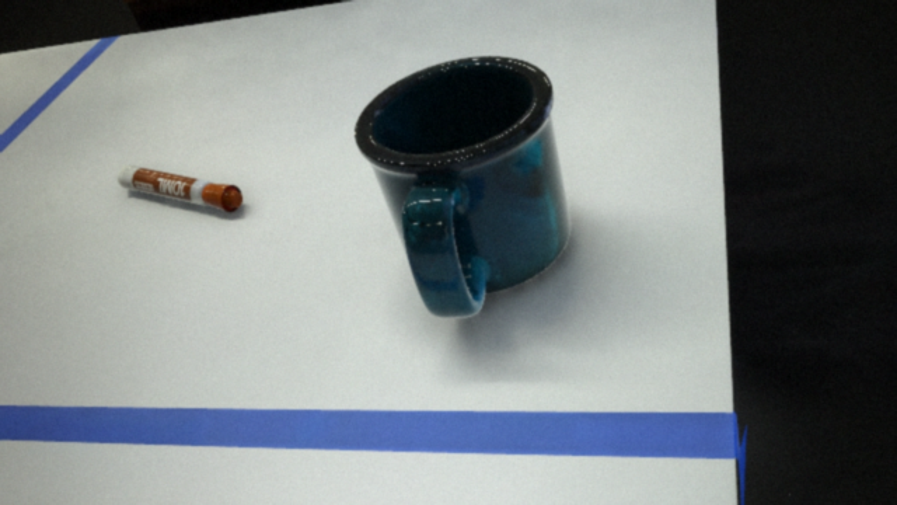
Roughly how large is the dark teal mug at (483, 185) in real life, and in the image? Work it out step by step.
Physical span ≈ 12.9 cm
Edges: (433, 66), (524, 281)
Apparent span = sqrt((524 - 433)^2 + (281 - 66)^2) = 233 px
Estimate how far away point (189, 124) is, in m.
0.717
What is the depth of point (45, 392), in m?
0.497
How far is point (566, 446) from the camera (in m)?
0.380
